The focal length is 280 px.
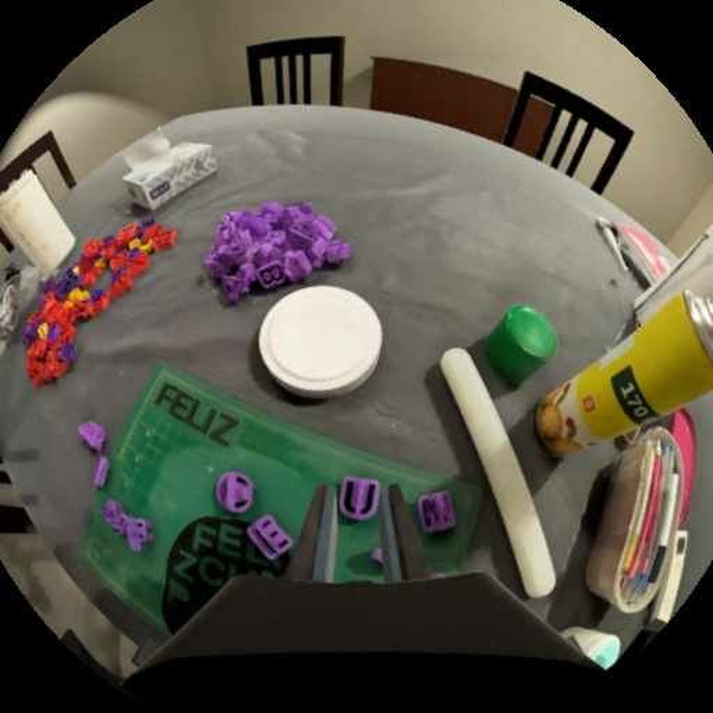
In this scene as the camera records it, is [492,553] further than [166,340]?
No

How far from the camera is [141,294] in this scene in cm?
26.1

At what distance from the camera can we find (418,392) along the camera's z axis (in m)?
0.223

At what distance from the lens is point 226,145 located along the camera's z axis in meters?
0.478

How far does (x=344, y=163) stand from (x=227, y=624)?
20.97 inches

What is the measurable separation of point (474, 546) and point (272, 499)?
0.154 m

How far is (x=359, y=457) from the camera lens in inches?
7.67

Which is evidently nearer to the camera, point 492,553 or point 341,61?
point 492,553

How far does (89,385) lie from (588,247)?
0.755 metres

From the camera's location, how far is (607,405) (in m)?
0.126

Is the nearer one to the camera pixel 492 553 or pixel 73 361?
pixel 492 553

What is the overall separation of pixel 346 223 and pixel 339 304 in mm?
145

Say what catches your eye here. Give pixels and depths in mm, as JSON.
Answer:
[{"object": "yellow spray can", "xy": [666, 351], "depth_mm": 81}, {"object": "green cap", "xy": [536, 343], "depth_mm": 200}, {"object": "white round lid", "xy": [344, 340], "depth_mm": 222}, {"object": "white rolling pin", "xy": [521, 539], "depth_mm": 148}]

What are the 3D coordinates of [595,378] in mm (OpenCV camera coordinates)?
(158, 14, 140)

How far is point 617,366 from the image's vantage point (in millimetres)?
119

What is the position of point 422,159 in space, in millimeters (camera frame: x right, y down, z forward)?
(127, -380, 443)

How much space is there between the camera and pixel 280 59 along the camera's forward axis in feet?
1.886

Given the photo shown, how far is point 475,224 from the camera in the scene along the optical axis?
0.341m
